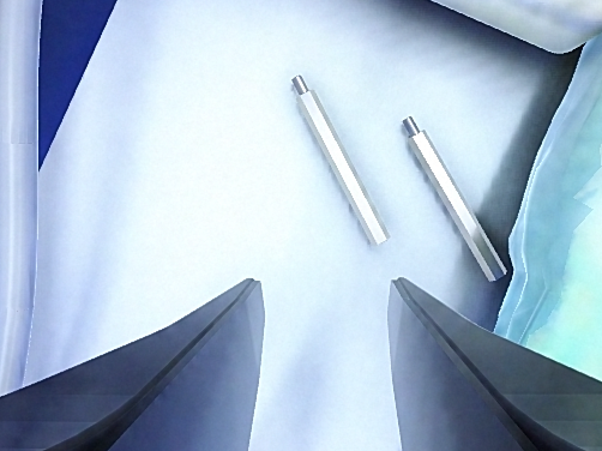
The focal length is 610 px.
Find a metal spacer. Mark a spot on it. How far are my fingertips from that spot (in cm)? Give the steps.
Where the fingertips would meet: pixel (326, 295), depth ≈ 11.3 cm
Metal spacer: pixel (338, 162), depth ≈ 16.1 cm
Ahead = object depth - fingertip depth = 16.1 - 11.3 = 4.8 cm
Right of the fingertips ≈ 0.3 cm
Down from the fingertips ≈ -2.8 cm
Distance = √(ahead² + right² + down²) = √(4.8² + 0.3² + (-2.8)²) = 5.6 cm
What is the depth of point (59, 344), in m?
0.168
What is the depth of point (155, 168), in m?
0.166
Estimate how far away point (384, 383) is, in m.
0.168
